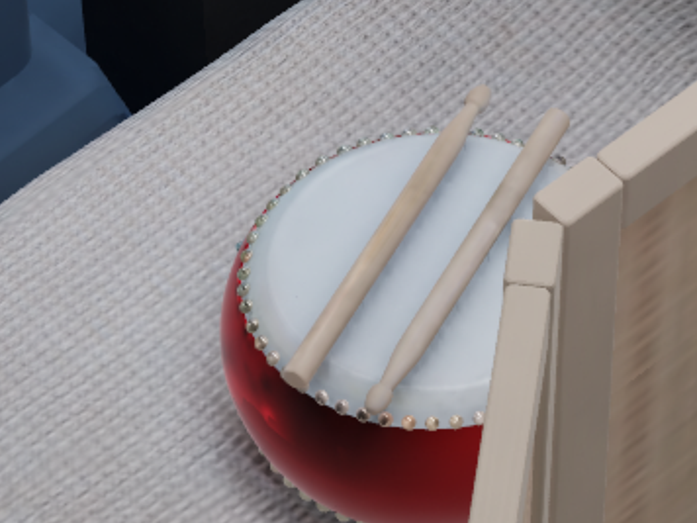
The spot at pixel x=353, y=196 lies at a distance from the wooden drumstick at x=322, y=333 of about 0.12m.
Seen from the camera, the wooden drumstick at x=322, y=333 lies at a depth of 2.76m.
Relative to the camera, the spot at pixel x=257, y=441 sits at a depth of 2.84m.
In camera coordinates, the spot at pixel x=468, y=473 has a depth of 2.78m.
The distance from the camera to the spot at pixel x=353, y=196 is 2.84m.
